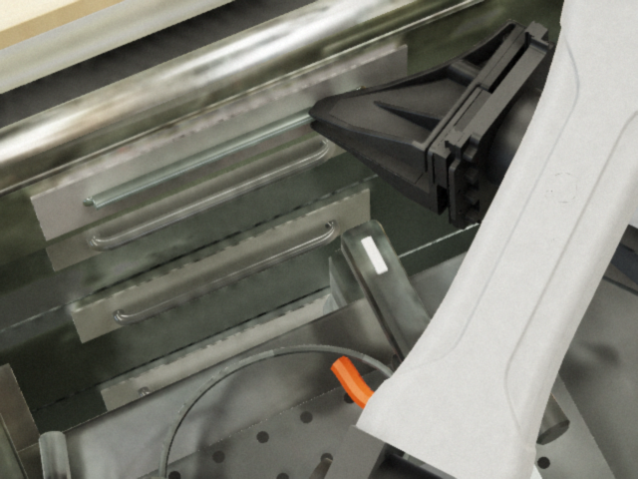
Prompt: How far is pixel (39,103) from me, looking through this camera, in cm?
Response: about 121.1 cm

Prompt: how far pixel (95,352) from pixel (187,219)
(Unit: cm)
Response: about 20.6 cm

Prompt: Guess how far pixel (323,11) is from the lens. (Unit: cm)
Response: about 109.7 cm

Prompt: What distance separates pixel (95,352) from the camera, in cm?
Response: about 150.1 cm

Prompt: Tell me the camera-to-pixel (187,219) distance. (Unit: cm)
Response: about 133.3 cm

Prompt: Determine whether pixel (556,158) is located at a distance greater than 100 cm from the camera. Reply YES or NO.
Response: NO

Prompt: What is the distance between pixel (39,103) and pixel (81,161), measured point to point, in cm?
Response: about 10.5 cm

